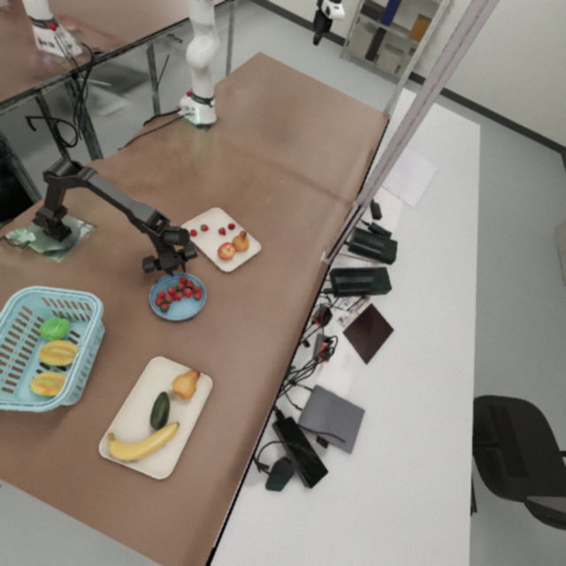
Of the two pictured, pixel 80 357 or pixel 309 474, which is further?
pixel 309 474

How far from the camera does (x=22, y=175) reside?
173.4 centimetres

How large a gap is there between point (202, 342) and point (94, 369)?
34.0cm

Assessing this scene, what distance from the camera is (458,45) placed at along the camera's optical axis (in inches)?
26.00

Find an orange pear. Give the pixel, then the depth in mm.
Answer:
[180,383], 907 mm

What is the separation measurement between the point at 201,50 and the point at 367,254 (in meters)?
1.200

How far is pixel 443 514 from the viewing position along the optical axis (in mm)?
962

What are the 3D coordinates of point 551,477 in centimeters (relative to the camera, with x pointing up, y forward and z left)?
(-92.6, 139.7, -128.1)

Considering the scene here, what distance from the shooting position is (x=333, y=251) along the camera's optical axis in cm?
130.7

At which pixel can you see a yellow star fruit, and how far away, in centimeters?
(68, 353), 87.3 centimeters

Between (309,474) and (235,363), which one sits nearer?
(309,474)

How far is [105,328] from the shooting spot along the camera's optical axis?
99.7cm

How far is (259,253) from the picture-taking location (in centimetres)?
130.8

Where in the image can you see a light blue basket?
[78, 368]

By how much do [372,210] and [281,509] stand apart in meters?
1.390

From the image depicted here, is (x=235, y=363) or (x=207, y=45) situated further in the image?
(x=207, y=45)

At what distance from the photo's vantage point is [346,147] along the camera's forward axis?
6.196ft

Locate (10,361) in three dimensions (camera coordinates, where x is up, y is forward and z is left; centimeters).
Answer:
(-21.6, 80.8, 75.3)

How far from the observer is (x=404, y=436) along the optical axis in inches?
41.63

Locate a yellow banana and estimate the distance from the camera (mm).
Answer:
[162, 436], 845 mm

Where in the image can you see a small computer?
[318, 421]

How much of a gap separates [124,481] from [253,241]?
0.945 metres
